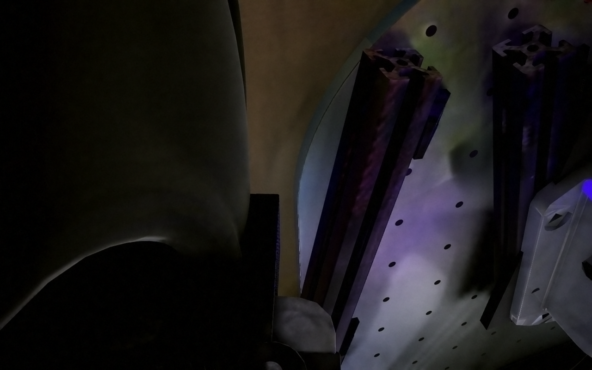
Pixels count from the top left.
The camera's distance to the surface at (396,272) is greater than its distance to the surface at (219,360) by 23.1cm.
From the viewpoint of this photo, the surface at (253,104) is 21.7cm away.
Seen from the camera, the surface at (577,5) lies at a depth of 23.1cm.
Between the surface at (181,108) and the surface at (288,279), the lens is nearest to the surface at (181,108).
